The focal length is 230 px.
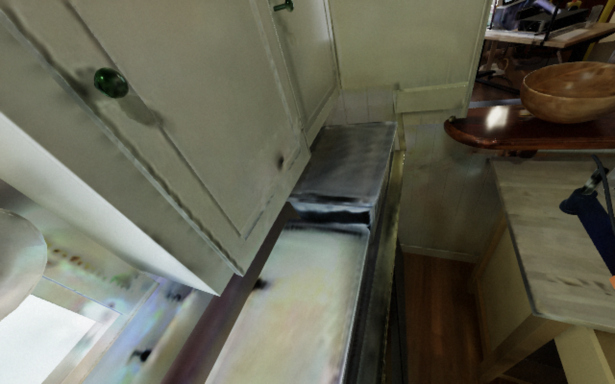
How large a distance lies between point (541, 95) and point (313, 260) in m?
0.899

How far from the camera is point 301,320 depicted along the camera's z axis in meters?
0.564

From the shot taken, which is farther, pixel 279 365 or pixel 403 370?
pixel 403 370

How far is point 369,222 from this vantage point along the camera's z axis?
70.9 centimetres

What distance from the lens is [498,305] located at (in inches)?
40.33

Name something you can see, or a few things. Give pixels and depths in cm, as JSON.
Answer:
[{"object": "pale box lid", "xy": [298, 329], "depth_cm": 54.9}, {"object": "large wooden bowl", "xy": [585, 95], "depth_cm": 80.7}]

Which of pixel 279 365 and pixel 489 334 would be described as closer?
pixel 279 365

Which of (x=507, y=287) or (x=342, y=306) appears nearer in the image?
(x=342, y=306)

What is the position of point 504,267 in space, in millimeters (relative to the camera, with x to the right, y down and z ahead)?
(855, 327, 983)

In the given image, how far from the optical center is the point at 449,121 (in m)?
0.960

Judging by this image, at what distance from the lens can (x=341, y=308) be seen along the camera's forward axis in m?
0.562

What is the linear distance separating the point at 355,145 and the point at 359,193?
0.255 metres

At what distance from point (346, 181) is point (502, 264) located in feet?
2.918

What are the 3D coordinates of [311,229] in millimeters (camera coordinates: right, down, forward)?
(15, 128, 765)

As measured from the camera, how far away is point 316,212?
0.755 meters

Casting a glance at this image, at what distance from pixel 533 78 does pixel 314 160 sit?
877 mm

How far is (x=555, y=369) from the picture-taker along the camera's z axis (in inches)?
31.74

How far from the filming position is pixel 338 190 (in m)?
0.676
